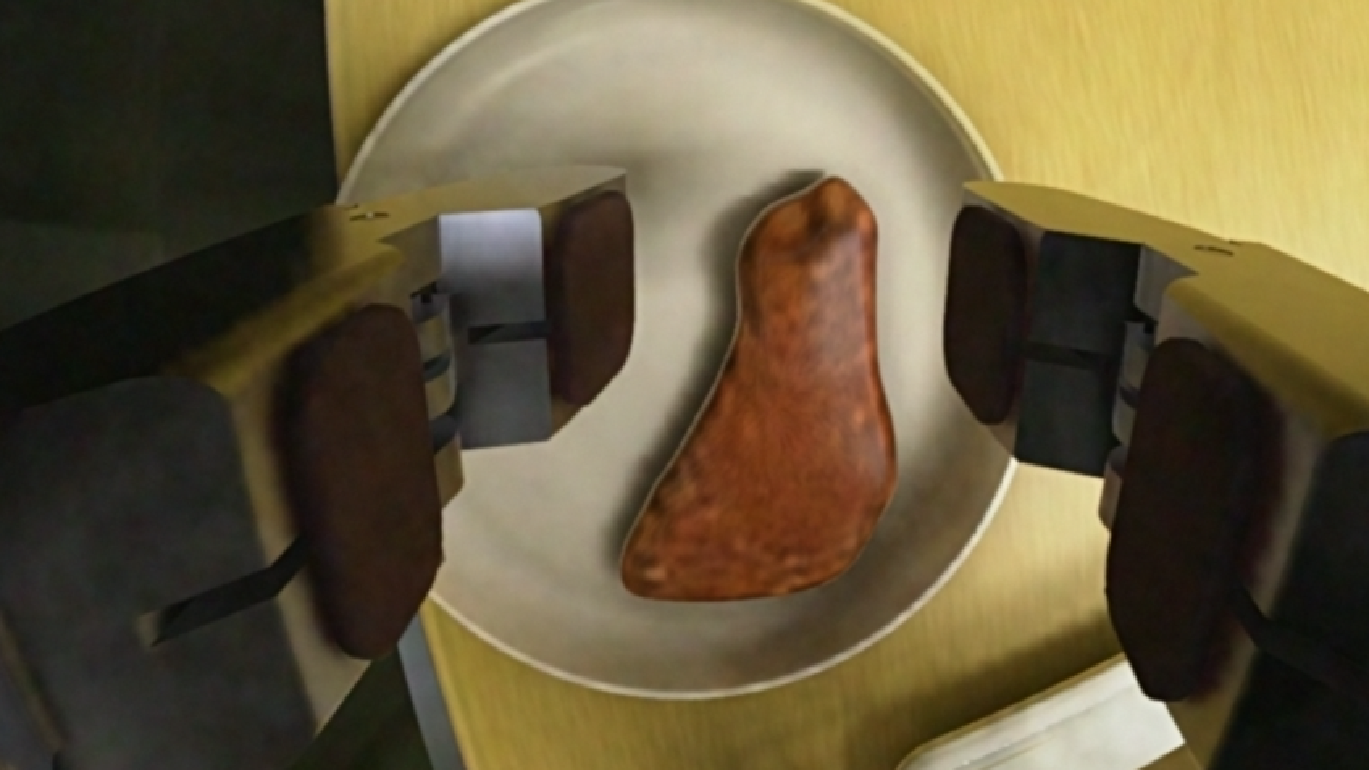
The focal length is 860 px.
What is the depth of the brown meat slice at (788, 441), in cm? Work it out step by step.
Actual span ≈ 12.4 cm
Edge pixels: (726, 602), (876, 218)
Span in pixels = sqrt((876 - 726)^2 + (602 - 218)^2) = 412 px
Depth = focal length * actual span / span in pixels = 860 * 12.4 / 412 = 25.9 cm
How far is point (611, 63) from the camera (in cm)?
25.6
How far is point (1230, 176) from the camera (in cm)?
26.3
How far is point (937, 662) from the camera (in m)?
0.28
